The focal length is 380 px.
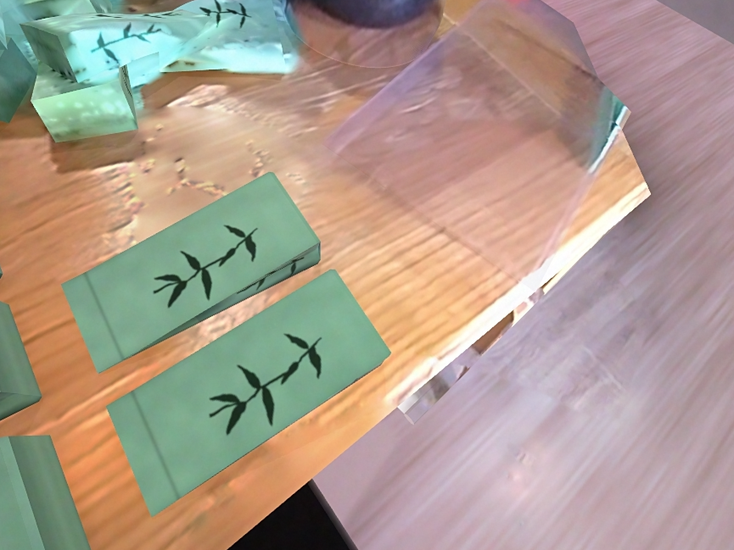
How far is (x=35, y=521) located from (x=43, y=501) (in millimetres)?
10

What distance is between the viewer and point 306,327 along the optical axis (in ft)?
0.654

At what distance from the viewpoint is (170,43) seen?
0.270 metres

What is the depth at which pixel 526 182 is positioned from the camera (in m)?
0.307

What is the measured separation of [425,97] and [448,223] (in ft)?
0.420

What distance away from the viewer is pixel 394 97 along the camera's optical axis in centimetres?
32.0

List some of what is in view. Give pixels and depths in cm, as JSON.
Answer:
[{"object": "green packet", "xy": [215, 419], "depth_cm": 18.4}, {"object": "clear plastic sheet", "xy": [491, 156], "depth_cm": 31.2}]

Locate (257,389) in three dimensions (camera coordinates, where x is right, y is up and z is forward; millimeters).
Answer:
(-55, -57, 189)

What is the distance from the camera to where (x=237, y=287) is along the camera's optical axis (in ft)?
0.676

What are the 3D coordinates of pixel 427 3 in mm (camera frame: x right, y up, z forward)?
(47, 217, 303)

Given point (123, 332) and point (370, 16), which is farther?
point (370, 16)

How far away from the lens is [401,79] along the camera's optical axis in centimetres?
33.1

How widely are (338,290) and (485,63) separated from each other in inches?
11.50

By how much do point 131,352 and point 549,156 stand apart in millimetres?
337

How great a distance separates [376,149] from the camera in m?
0.291

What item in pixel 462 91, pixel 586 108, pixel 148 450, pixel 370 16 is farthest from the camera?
pixel 586 108

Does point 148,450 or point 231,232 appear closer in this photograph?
point 148,450

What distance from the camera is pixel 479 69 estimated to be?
0.359 metres
